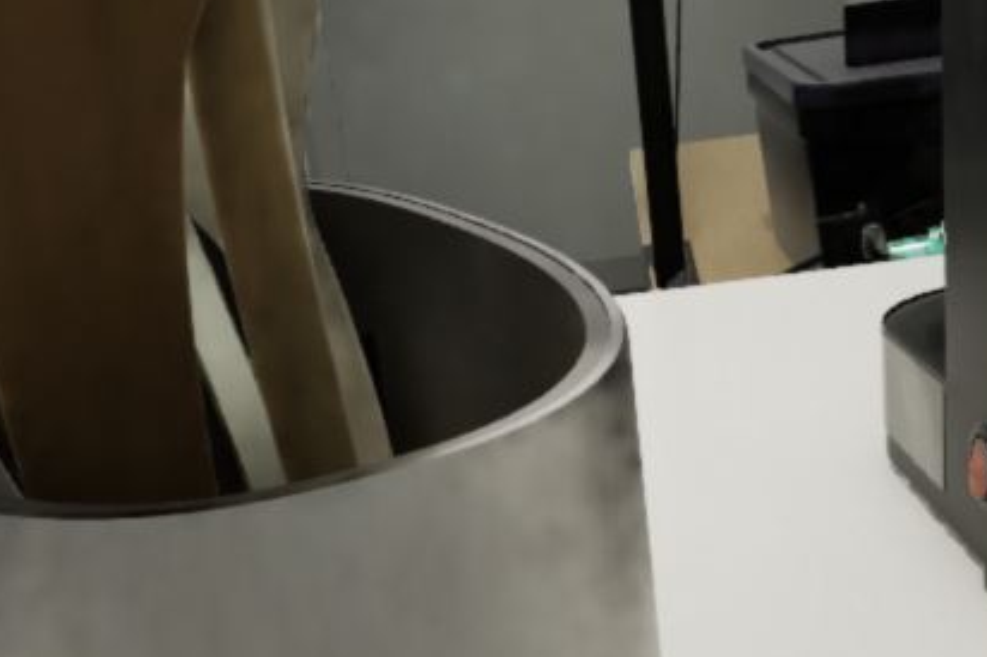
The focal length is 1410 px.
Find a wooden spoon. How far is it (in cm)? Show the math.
Position in the image: (276, 300)
Edges: (218, 229), (304, 213)
Size in pixels = √((304 - 218)² + (229 - 213)²) = 87 px
Physical size ≈ 1.1 cm
Distance = focal length × physical size / size in pixels = 1410 × 1.1 / 87 = 17.8 cm
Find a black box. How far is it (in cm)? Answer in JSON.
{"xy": [868, 41], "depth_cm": 120.6}
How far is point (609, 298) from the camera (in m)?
0.182
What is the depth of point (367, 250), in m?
0.286
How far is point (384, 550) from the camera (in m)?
0.136
